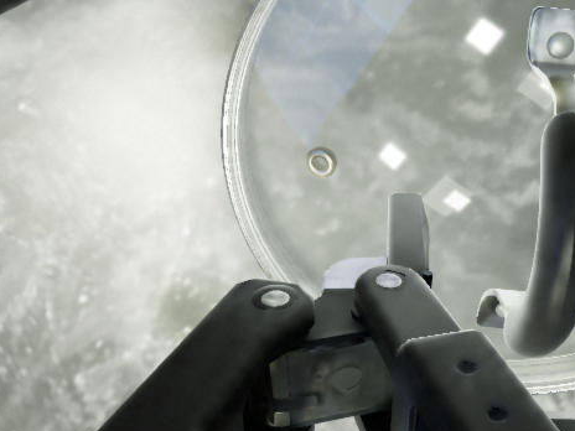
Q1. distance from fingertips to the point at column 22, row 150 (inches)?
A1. 6.0 in

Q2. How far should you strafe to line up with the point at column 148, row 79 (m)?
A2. left 0.099 m

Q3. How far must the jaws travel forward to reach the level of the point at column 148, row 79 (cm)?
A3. 5.5 cm

